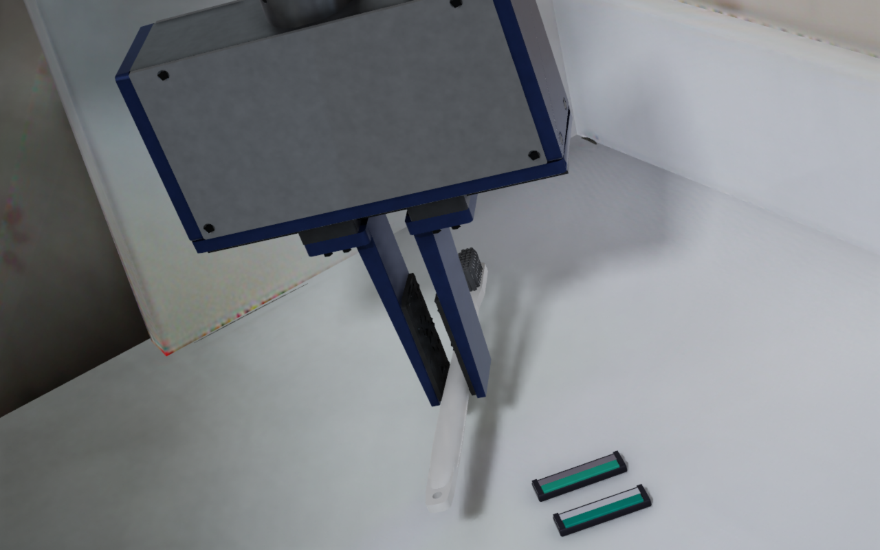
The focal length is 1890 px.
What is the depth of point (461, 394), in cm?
78.4
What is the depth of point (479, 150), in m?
0.713
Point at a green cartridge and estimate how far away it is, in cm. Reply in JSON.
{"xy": [614, 511], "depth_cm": 74.8}
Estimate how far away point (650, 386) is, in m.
0.821
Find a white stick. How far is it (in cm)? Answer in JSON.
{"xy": [438, 502], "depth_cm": 73.2}
